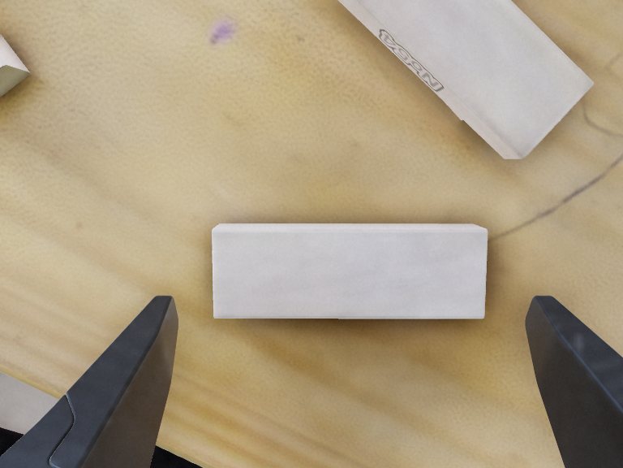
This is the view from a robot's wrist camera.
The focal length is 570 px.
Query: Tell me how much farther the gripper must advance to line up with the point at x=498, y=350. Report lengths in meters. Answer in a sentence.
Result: The forward offset of the point at x=498, y=350 from the gripper's fingertips along the gripper's axis is 0.016 meters.
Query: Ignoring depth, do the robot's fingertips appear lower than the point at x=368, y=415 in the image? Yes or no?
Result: No.
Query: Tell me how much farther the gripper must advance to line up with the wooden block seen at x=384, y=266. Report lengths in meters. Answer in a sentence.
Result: The forward offset of the wooden block seen at x=384, y=266 from the gripper's fingertips along the gripper's axis is 0.018 meters.
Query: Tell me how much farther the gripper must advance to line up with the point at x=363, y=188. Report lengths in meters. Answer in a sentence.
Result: The forward offset of the point at x=363, y=188 from the gripper's fingertips along the gripper's axis is 0.042 meters.
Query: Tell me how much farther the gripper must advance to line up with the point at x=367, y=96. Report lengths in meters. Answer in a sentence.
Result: The forward offset of the point at x=367, y=96 from the gripper's fingertips along the gripper's axis is 0.056 meters.
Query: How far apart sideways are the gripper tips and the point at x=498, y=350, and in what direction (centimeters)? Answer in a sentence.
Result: In the left-right direction, the point at x=498, y=350 is displaced from the claw by 4.7 centimeters right.
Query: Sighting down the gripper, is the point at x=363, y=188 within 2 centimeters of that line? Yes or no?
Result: Yes
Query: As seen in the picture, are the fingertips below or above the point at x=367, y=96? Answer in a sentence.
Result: The fingertips appear below the point at x=367, y=96 in the picture.
